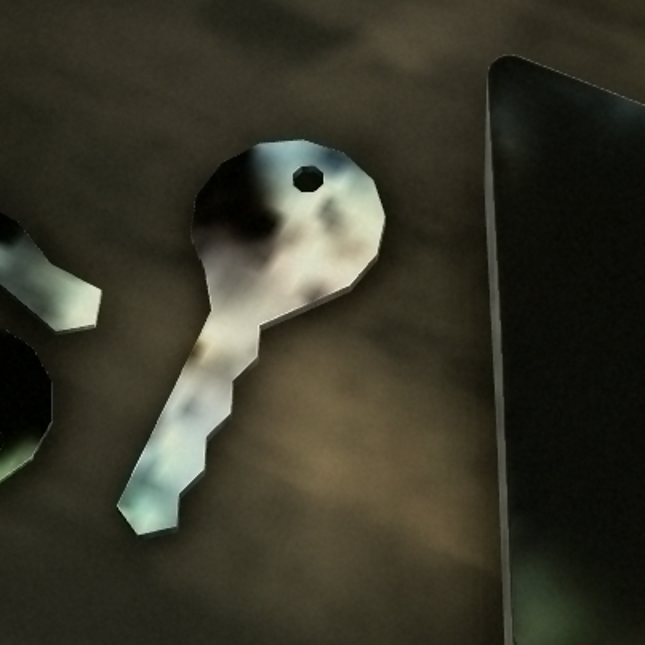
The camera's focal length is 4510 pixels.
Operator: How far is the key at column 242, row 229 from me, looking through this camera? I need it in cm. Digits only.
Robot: 59.9
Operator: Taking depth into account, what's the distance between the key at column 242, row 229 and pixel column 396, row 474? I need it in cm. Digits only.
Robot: 4.1
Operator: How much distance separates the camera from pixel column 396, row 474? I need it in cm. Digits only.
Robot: 58.2
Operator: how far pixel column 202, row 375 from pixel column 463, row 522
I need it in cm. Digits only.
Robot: 4.0
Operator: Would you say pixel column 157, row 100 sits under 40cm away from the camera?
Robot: No.
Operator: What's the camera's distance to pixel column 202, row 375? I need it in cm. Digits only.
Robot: 58.7
